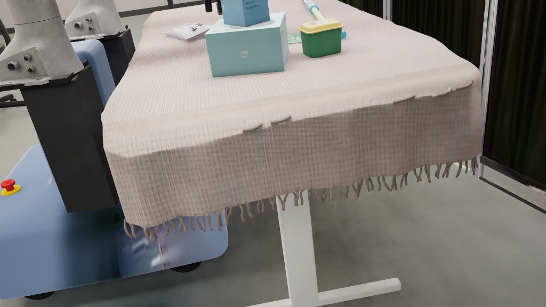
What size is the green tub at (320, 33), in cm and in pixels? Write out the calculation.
Physical size ≈ 9.4 cm
Edge pixels: (301, 42), (341, 34)
Size in the image = √((341 - 301)² + (42 - 34)²) = 41 px
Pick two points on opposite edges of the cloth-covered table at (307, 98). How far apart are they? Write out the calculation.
Physical size ≈ 69.7 cm
Edge pixels: (102, 136), (477, 67)
Size in the image = √((477 - 102)² + (136 - 67)²) = 381 px
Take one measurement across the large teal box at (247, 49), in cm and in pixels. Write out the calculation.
Physical size ≈ 9.9 cm
Edge pixels: (245, 27), (250, 74)
Size in the image = √((250 - 245)² + (74 - 27)²) = 47 px
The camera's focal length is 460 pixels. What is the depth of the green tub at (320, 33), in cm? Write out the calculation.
Distance from the camera = focal length · physical size / size in the image = 460 · 9.4 / 41 = 105.5 cm
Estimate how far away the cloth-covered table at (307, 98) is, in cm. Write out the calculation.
Distance from the camera = focal length · physical size / size in the image = 460 · 69.7 / 381 = 84.2 cm
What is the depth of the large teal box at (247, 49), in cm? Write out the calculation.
Distance from the camera = focal length · physical size / size in the image = 460 · 9.9 / 47 = 96.9 cm
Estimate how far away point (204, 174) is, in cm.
81.4
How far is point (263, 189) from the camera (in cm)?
85.8
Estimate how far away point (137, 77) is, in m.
1.097
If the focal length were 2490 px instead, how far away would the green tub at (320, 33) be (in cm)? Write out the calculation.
Distance from the camera = focal length · physical size / size in the image = 2490 · 9.4 / 41 = 570.9 cm
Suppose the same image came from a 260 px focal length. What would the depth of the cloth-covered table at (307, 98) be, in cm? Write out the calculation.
Distance from the camera = focal length · physical size / size in the image = 260 · 69.7 / 381 = 47.6 cm
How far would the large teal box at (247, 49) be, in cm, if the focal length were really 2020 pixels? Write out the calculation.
Distance from the camera = focal length · physical size / size in the image = 2020 · 9.9 / 47 = 425.5 cm
